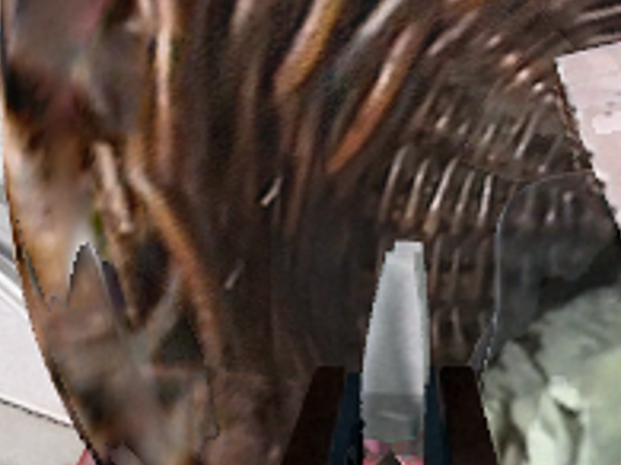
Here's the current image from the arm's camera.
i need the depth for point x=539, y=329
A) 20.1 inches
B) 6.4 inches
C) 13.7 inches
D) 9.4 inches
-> B) 6.4 inches
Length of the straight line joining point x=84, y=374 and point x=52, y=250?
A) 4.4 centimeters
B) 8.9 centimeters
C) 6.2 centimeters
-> A) 4.4 centimeters
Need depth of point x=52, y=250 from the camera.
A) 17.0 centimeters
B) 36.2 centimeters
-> A) 17.0 centimeters
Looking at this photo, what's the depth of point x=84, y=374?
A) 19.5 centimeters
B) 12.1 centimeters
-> A) 19.5 centimeters
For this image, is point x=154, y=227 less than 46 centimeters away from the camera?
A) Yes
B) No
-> A) Yes
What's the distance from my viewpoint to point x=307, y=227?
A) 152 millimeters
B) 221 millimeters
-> B) 221 millimeters
